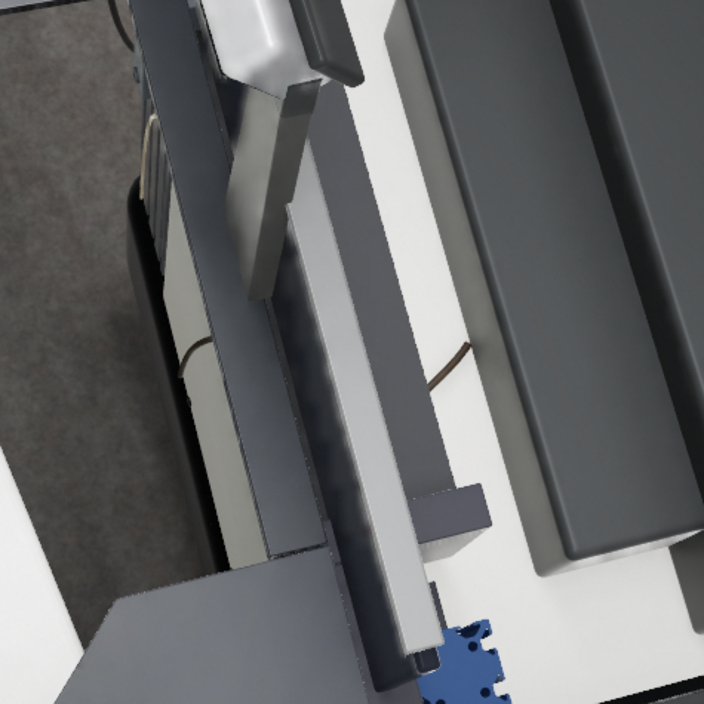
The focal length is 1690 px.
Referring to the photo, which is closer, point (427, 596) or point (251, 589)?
point (427, 596)

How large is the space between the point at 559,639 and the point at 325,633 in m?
0.223

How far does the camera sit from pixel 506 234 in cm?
86.5

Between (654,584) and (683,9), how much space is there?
0.994 ft

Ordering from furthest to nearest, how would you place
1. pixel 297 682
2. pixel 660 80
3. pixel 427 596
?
pixel 660 80, pixel 297 682, pixel 427 596

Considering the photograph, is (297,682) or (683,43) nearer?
(297,682)

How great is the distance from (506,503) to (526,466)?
48 millimetres

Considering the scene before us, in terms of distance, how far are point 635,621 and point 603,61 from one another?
0.295 m

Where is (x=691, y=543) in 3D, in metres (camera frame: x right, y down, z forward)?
(0.175, 0.099, 0.869)

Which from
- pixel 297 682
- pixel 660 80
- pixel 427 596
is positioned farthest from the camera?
pixel 660 80

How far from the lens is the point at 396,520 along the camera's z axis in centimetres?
61.3

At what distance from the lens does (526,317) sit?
2.805 ft

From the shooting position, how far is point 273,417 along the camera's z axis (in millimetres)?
727

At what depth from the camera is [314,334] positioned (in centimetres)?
66.0

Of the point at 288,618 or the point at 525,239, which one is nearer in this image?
the point at 288,618

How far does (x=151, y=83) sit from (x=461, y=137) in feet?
0.616

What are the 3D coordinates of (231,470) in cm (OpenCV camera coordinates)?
(-8.1, 8.0, 114.2)

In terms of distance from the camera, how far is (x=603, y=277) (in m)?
0.866

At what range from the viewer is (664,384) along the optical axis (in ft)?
2.806

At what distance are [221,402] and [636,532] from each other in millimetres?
364

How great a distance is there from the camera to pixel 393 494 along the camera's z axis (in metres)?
0.615

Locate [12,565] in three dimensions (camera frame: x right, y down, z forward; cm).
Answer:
(-16.2, 10.2, 80.3)

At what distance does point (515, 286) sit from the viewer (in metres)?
0.858
